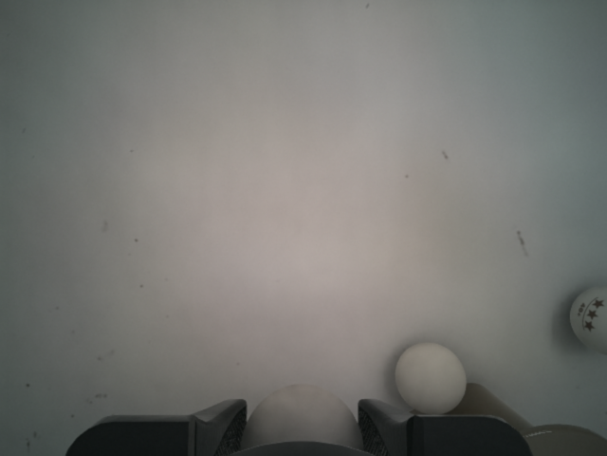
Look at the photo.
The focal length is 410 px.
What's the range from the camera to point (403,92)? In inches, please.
Approx. 9.1 inches
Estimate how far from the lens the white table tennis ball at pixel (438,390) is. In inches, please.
Approx. 8.9 inches
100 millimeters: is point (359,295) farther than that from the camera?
Yes
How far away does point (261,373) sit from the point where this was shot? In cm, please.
Approx. 26.8 centimeters
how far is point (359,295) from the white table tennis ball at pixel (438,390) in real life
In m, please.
Approx. 0.069 meters
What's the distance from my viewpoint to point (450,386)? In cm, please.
Approx. 22.6 centimeters
